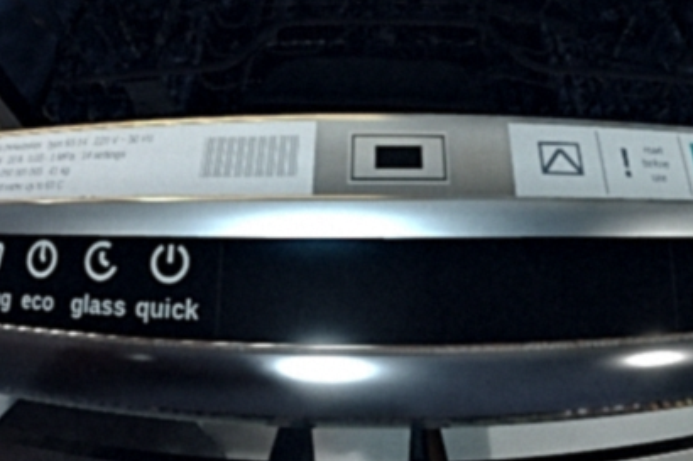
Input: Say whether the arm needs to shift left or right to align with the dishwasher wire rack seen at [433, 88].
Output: right
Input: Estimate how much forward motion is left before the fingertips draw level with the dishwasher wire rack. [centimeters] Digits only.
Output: 29.1
